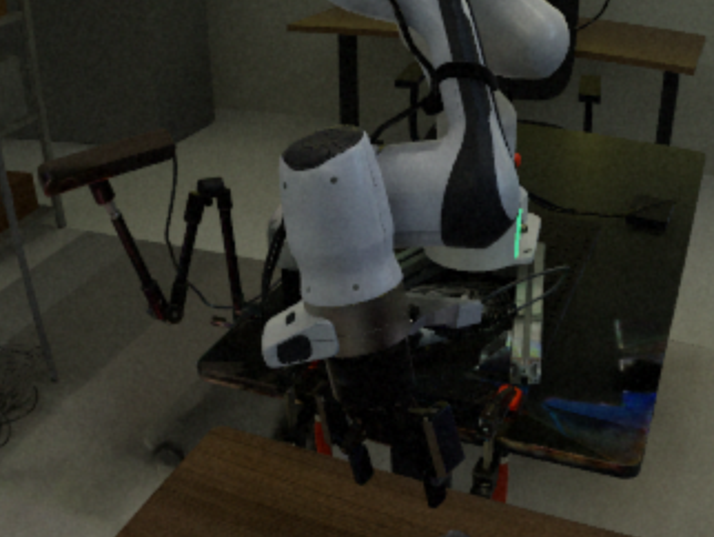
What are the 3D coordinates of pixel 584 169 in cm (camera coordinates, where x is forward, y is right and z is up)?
(173.1, 48.4, 22.0)

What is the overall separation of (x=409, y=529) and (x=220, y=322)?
497 mm

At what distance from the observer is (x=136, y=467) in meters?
2.04

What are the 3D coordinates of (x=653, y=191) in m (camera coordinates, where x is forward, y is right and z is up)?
(1.618, 0.601, 0.168)

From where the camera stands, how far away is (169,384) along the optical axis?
2.36m

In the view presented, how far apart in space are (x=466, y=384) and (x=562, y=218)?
55.9 cm

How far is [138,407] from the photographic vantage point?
227.0cm

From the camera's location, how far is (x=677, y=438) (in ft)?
6.66

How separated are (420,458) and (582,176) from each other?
3.688ft

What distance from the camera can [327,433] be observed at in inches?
31.12

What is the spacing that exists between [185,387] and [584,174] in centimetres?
128.6

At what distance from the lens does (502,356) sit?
1.02m

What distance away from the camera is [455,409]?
0.99 meters

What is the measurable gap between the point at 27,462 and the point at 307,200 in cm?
176.0

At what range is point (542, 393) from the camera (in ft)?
3.32

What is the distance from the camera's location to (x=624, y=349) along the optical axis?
1.10 metres

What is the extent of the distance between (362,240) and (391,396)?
143 mm

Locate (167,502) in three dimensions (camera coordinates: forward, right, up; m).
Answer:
(0.927, -0.227, -0.267)
